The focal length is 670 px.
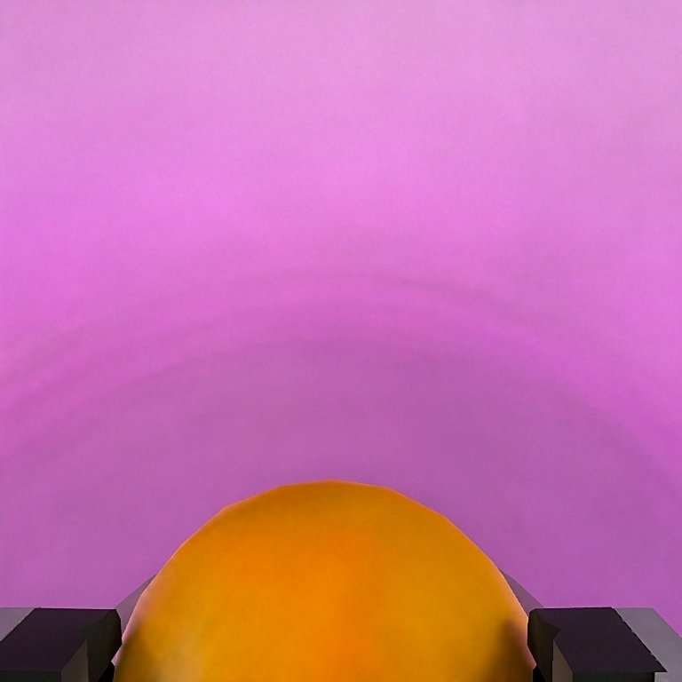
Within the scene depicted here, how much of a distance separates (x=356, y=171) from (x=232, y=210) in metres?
0.02

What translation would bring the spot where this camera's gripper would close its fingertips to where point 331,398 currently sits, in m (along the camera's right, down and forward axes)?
(0.000, -0.028, 0.069)

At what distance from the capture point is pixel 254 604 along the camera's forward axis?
7.5 cm

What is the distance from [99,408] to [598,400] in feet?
0.38

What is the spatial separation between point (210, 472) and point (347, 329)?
0.05 meters

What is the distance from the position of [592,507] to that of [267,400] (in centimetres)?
8.3

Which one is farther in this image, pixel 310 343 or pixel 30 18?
pixel 310 343

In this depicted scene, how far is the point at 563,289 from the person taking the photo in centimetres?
14.0

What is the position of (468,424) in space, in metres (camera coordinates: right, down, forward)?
(0.030, 0.020, 0.159)

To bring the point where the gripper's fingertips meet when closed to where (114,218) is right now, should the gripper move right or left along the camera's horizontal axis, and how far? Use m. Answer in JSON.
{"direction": "left", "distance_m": 0.038}

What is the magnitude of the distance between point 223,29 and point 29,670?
0.257ft

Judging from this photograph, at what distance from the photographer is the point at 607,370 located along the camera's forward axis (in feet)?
0.50

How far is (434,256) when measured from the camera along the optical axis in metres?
0.14

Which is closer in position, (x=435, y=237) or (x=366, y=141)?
(x=366, y=141)

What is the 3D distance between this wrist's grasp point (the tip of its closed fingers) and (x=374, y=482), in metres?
0.07

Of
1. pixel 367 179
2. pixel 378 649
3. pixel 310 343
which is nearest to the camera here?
pixel 378 649

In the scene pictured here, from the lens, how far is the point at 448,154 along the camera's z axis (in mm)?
113

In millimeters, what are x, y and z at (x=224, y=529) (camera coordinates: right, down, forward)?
(-15, 24, 85)

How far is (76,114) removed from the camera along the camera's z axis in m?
0.10

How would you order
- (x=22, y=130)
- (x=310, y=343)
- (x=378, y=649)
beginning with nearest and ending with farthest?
1. (x=378, y=649)
2. (x=22, y=130)
3. (x=310, y=343)

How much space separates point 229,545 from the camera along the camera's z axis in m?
0.08

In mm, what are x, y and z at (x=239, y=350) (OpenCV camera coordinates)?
(-23, 2, 153)

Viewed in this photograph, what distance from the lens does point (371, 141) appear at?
111mm

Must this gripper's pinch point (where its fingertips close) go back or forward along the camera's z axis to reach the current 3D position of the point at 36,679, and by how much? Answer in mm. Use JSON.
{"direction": "back", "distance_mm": 19}

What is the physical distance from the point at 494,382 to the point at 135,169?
9.3 centimetres

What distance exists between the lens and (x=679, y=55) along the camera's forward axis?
0.09 meters

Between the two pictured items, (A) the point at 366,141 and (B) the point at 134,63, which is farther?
(A) the point at 366,141
